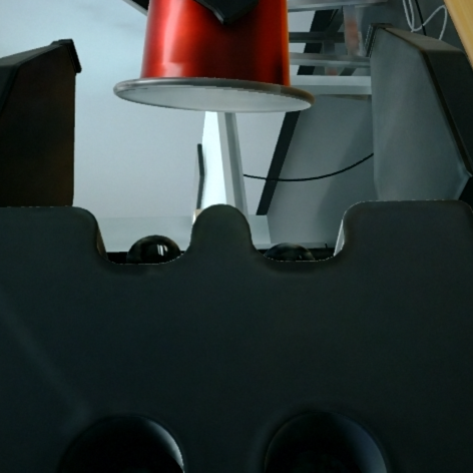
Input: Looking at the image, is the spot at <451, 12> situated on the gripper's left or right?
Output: Right.
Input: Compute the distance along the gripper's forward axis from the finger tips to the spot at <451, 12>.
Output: 10.4 inches.
